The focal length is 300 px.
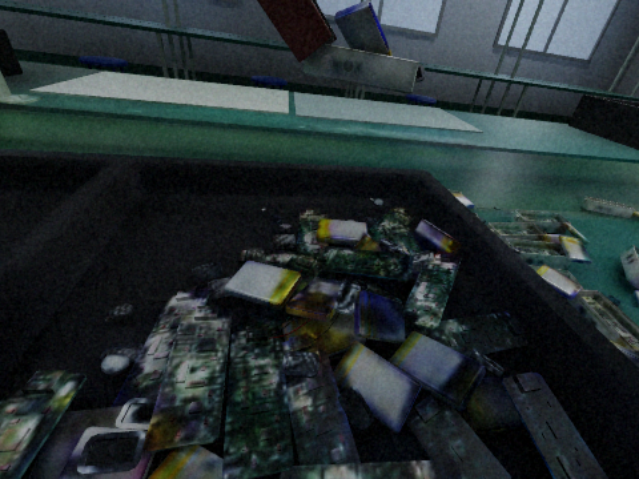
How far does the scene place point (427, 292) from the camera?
141mm

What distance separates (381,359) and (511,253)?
0.104 metres

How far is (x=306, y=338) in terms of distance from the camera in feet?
0.380

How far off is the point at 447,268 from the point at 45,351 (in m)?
0.172

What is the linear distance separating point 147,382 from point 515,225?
33.3 centimetres

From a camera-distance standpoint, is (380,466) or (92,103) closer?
(380,466)

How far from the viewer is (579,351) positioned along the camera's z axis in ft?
0.364

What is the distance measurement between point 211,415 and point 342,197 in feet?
0.611

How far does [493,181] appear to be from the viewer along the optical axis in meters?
0.446

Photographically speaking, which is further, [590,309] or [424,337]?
[590,309]

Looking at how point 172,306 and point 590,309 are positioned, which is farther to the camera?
point 590,309

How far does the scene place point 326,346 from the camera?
0.391 feet

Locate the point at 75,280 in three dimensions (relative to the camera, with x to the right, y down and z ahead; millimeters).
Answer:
(-111, 19, 151)

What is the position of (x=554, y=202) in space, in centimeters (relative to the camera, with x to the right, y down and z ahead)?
(34.3, -5.3, 39.8)

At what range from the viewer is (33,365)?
0.388 feet

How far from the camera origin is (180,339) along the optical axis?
0.113m

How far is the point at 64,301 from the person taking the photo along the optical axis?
143 mm
